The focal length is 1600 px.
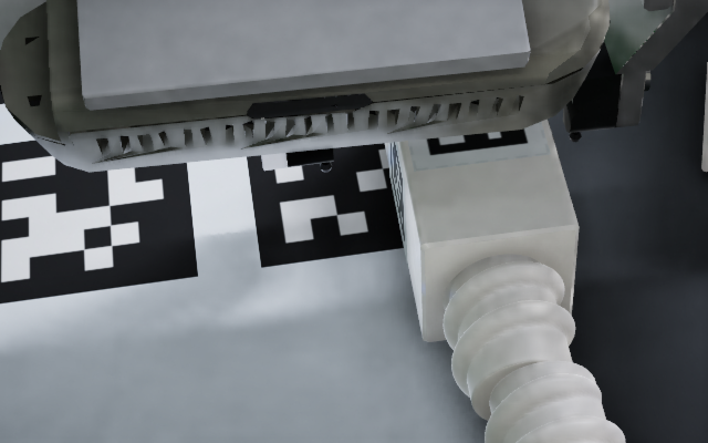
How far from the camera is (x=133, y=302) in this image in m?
0.329

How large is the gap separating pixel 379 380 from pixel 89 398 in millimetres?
57

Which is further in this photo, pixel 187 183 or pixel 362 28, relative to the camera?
pixel 187 183

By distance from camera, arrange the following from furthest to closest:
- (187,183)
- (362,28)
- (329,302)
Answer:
(187,183), (329,302), (362,28)

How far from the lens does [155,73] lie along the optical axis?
21.9cm

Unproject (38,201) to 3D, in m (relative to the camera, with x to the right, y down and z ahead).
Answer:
(-0.069, -0.004, 0.349)

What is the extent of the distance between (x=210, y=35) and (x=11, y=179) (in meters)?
0.145

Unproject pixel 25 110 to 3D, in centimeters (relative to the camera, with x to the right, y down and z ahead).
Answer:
(-4.7, -1.6, 23.1)

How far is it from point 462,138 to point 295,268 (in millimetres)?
46

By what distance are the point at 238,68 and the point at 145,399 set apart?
11.2cm

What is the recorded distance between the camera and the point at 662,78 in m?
0.367

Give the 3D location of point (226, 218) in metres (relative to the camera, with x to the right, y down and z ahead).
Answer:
(-0.027, -0.001, 0.343)

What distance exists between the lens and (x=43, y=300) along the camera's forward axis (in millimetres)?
331

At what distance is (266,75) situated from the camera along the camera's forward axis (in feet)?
0.717

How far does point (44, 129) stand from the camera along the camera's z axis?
23.0 cm

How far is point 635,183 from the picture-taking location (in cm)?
34.5

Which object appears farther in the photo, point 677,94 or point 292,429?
point 677,94

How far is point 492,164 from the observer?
1.016 ft

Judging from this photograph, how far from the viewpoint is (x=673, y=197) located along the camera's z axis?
1.123 ft

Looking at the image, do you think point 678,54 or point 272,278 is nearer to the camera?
point 272,278

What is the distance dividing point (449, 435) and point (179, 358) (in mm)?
57

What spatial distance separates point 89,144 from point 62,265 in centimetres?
11.1

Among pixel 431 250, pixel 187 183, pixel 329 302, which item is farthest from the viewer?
pixel 187 183
